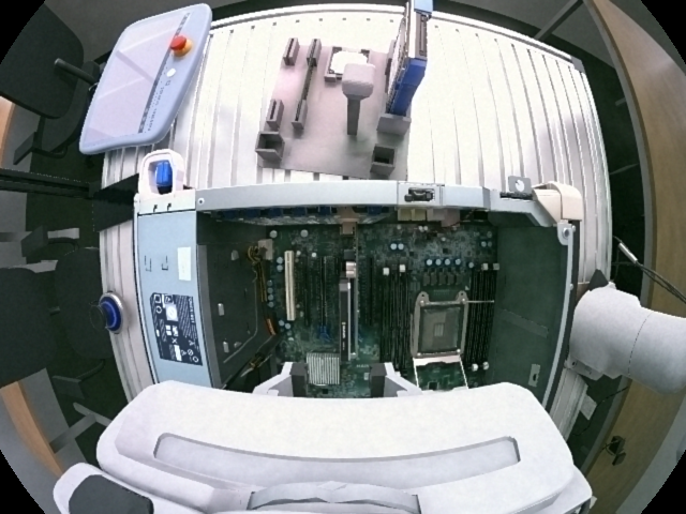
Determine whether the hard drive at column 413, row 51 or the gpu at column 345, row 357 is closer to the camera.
the hard drive
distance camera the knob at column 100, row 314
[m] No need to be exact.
0.32 meters
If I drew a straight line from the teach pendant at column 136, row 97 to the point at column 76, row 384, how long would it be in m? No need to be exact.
1.00 meters
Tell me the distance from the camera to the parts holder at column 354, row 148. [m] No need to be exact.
0.35 meters
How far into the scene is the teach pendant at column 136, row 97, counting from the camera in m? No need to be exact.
0.30 meters
